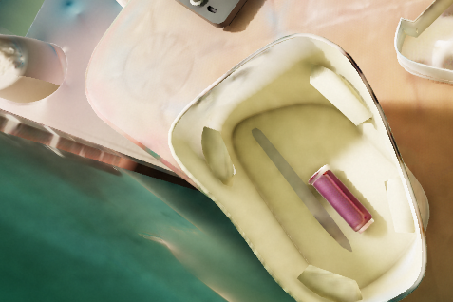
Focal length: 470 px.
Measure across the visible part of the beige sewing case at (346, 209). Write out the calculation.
Actual size ≈ 18.9 cm
Edge pixels: (230, 69), (414, 290)
Size in pixels = √((414 - 230)² + (290 - 69)²) = 288 px
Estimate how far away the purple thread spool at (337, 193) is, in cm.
38.3
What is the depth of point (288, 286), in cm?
30.0
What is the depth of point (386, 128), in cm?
31.2
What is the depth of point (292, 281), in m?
0.318
